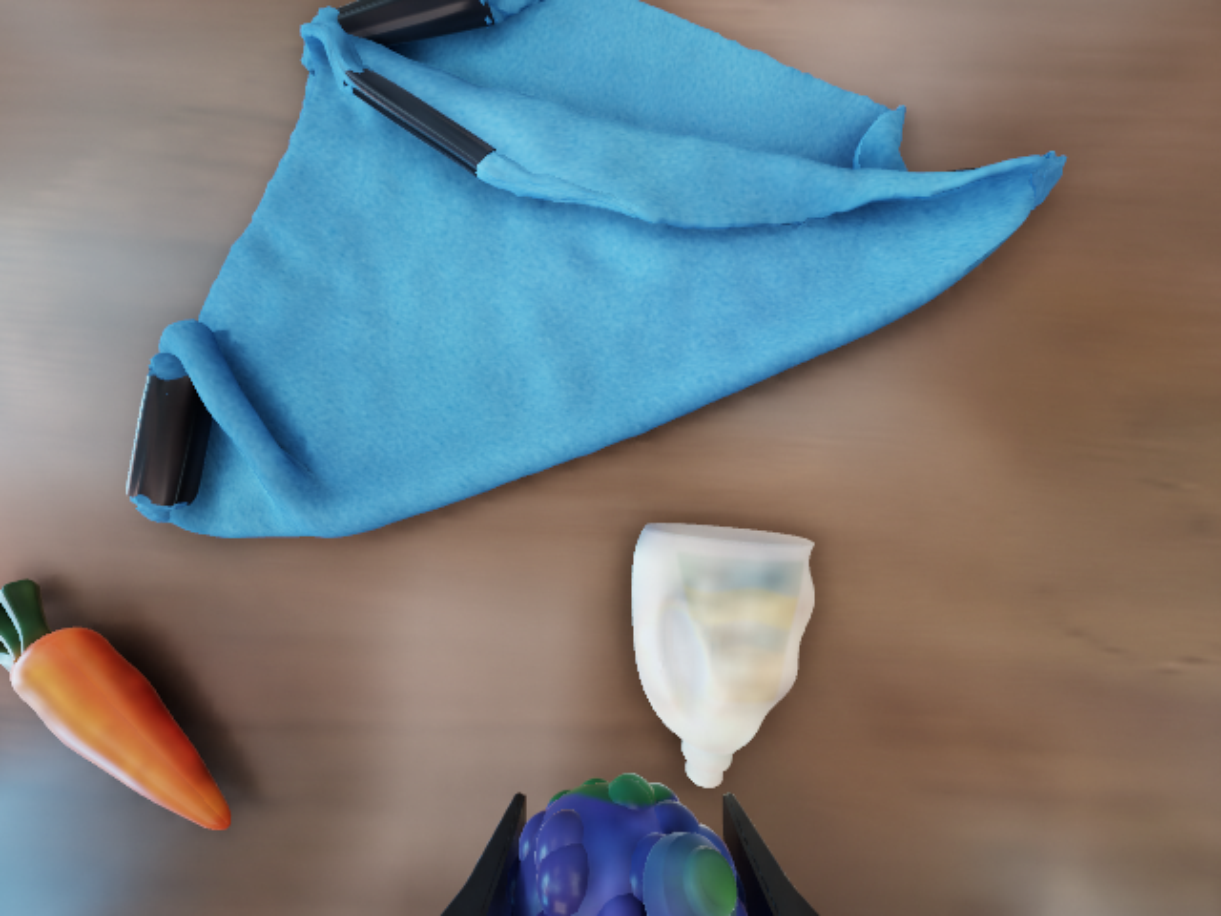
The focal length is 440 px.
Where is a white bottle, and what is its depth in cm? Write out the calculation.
Location: (693, 632)
Opposite edges: (709, 787), (727, 526)
Span in the image = sqrt((727 - 709)**2 + (787 - 526)**2) = 262 px
Actual span ~ 9.7 cm
Distance from the camera = focal length * actual span / span in the image = 440 * 9.7 / 262 = 16.3 cm
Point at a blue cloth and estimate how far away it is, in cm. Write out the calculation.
Location: (439, 224)
Opposite edges: (221, 269), (974, 269)
Span in the image = 974 - 221 = 753 px
Actual span ~ 25.4 cm
Distance from the camera = focal length * actual span / span in the image = 440 * 25.4 / 753 = 14.8 cm
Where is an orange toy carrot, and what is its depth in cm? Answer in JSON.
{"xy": [163, 764], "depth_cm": 16.6}
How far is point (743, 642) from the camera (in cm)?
14.8
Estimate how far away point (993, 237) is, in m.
0.139
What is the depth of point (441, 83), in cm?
13.9
